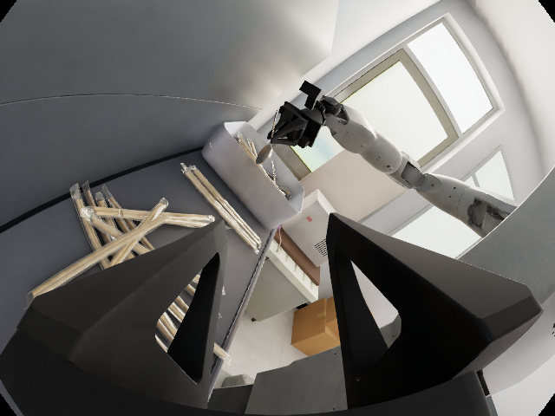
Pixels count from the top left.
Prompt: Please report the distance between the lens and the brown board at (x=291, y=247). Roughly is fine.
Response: 142 centimeters.

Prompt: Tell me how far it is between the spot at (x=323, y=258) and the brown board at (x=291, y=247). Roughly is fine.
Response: 24 centimeters.

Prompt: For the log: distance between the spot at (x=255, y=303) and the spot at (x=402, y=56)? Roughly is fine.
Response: 206 centimeters.

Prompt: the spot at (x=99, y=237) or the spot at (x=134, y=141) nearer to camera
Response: The spot at (x=99, y=237).

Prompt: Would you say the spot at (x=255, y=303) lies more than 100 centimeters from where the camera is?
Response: Yes.

